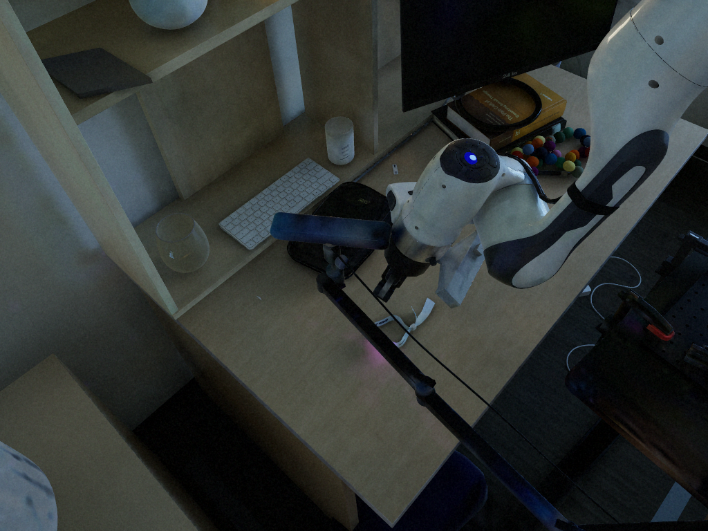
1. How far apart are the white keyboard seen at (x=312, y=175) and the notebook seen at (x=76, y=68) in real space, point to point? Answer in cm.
Roughly 59.6 centimeters
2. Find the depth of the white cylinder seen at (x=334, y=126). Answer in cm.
Roughly 124.5 centimeters
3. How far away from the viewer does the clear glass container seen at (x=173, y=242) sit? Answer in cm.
Roughly 104.1 centimeters
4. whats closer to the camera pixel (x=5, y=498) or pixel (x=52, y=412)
Pixel (x=5, y=498)
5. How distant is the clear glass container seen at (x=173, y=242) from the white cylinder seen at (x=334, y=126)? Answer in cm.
Roughly 45.0 centimeters
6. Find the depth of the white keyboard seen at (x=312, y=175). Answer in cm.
Roughly 128.0 centimeters
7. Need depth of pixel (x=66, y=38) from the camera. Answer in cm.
Roughly 81.9 centimeters
